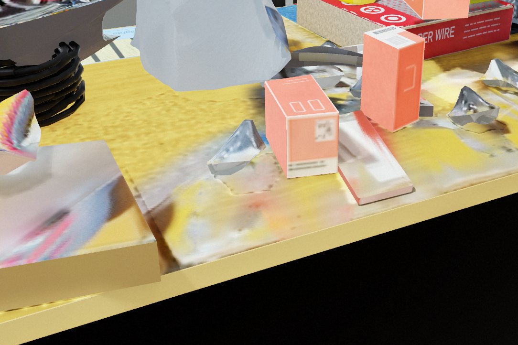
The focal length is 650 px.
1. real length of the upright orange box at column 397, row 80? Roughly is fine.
11 cm
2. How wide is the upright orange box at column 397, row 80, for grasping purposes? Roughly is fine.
6 cm
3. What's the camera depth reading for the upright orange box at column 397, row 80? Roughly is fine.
63 cm
